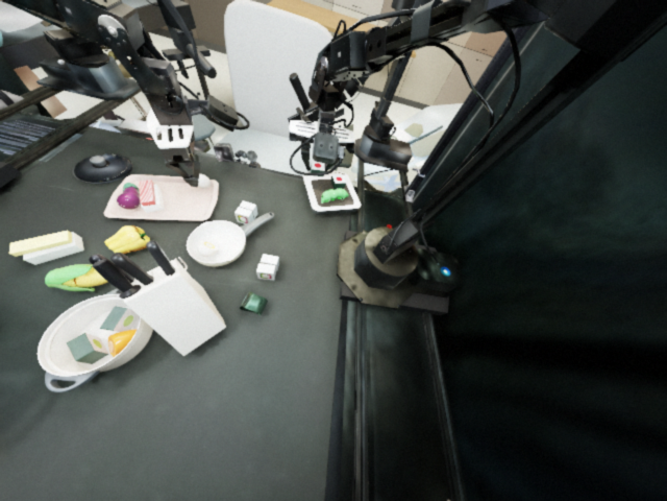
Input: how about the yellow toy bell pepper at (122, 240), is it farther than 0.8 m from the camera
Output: no
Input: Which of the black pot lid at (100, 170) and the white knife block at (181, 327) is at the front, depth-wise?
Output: the white knife block
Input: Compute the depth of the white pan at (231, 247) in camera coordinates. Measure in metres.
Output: 0.475 m
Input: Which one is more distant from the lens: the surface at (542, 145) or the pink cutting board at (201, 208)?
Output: the pink cutting board at (201, 208)
